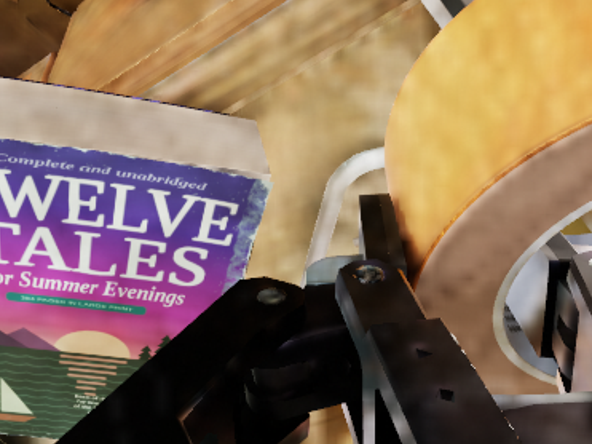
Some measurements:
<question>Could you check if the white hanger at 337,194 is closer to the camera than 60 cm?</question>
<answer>yep</answer>
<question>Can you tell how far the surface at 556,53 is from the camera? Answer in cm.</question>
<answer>12.8</answer>
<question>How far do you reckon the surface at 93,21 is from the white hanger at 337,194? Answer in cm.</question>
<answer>17.5</answer>
